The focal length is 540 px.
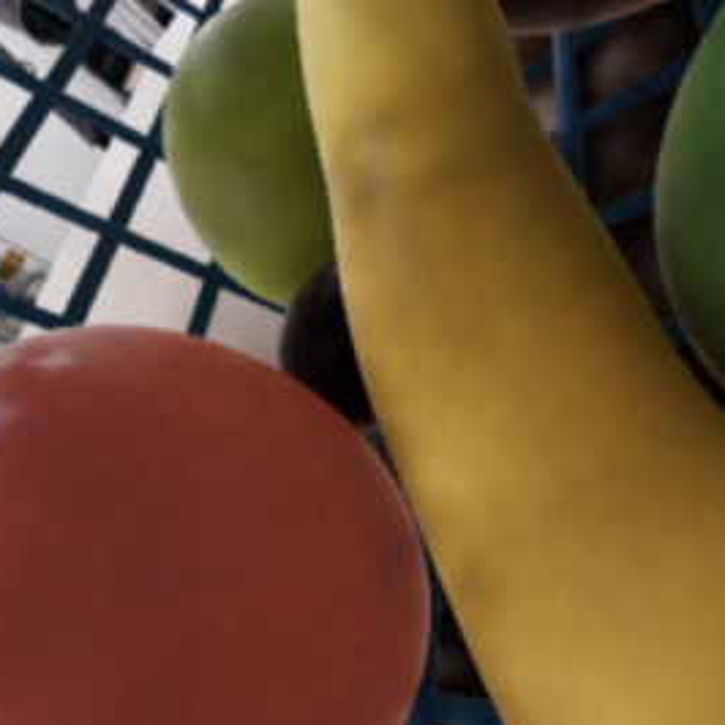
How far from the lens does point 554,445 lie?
0.051 meters

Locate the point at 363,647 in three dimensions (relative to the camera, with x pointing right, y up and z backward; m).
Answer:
(0.000, -0.035, -0.064)

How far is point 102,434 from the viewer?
0.188 feet

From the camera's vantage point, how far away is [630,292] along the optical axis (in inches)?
2.34

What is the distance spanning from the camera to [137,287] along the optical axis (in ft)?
1.145

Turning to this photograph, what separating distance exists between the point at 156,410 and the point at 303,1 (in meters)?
0.063

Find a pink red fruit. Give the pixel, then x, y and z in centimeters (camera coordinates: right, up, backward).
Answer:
[113, 511], at (-2.6, -1.6, -5.3)

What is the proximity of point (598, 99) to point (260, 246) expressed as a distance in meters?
0.088

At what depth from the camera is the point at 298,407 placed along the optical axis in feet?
0.252

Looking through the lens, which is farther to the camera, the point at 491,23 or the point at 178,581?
the point at 491,23

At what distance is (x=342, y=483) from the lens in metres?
0.072

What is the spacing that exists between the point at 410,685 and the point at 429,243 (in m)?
0.059

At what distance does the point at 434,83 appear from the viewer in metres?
0.069

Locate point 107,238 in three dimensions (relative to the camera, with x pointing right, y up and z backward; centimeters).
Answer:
(-6.5, 3.1, -13.1)

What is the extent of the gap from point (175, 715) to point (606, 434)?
1.91 inches

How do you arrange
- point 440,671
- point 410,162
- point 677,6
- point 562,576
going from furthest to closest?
1. point 677,6
2. point 440,671
3. point 410,162
4. point 562,576

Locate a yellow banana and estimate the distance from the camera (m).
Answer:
(712, 655), 0.038 m

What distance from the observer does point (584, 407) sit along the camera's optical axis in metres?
0.052

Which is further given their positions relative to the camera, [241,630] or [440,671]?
[440,671]
